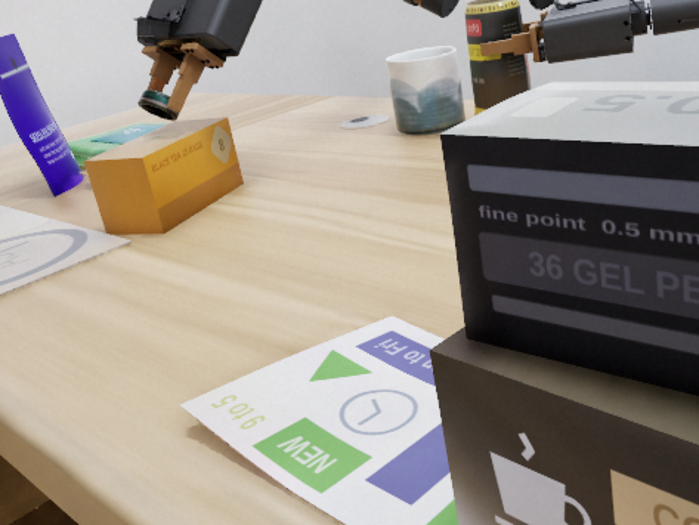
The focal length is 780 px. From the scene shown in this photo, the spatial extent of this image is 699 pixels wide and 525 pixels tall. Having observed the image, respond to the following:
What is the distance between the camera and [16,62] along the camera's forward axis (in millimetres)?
1013

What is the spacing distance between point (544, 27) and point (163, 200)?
1.385 ft

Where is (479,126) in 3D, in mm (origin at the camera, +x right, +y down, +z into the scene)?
(42, -44, 248)

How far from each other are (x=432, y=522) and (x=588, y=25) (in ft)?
1.934

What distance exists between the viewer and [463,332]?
0.928 ft

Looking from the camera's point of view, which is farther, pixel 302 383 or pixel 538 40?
pixel 538 40

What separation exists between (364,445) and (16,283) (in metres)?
0.447

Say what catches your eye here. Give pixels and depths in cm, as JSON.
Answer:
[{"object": "orange box", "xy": [164, 172], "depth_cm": 77.8}, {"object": "printed white paper sheet", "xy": [365, 471], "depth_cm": 37.5}]

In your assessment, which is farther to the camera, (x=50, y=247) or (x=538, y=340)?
(x=50, y=247)

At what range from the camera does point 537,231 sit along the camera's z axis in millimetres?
237

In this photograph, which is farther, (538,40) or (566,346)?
(538,40)

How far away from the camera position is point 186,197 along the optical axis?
0.809 meters

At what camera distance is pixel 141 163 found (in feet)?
2.472

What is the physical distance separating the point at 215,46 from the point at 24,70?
14.44 inches

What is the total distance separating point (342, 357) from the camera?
46.8 centimetres

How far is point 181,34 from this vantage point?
2.622 feet

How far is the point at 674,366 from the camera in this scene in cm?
22.2

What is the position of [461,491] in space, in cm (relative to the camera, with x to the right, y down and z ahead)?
(4.2, 8.6, 29.5)
